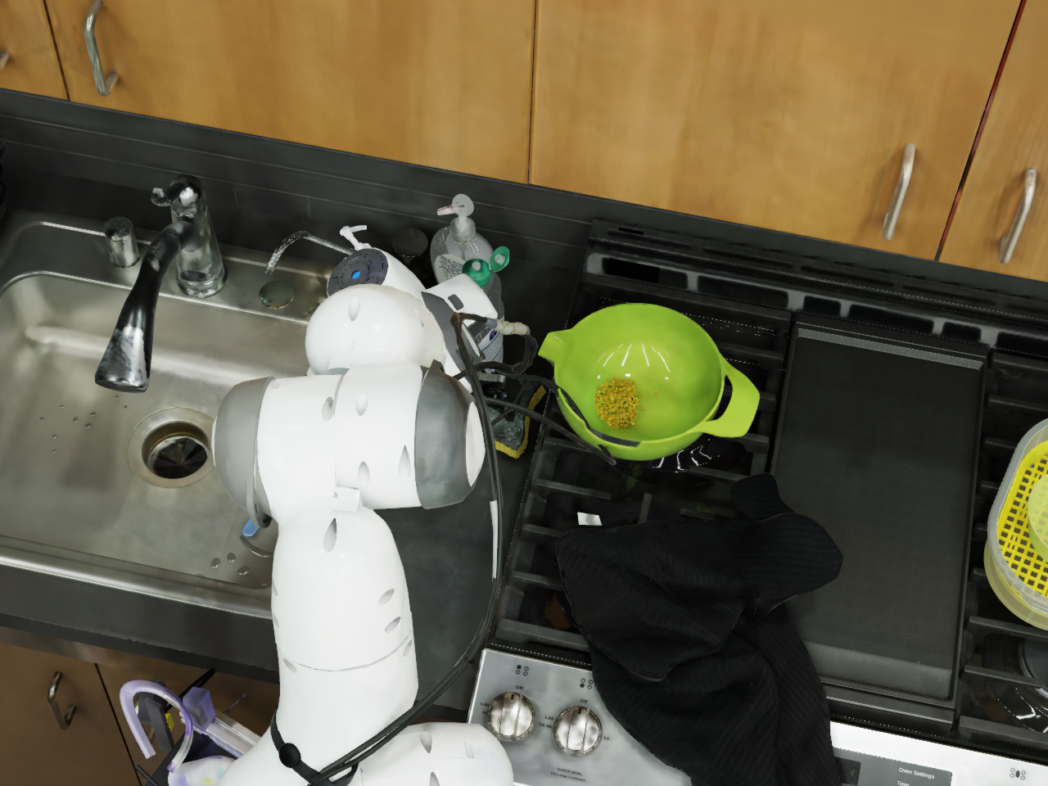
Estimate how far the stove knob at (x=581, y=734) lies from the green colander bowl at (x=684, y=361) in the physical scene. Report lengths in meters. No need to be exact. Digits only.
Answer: 0.5
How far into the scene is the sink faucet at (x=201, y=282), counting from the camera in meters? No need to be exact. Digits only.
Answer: 2.3
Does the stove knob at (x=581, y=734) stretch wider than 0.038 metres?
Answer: yes
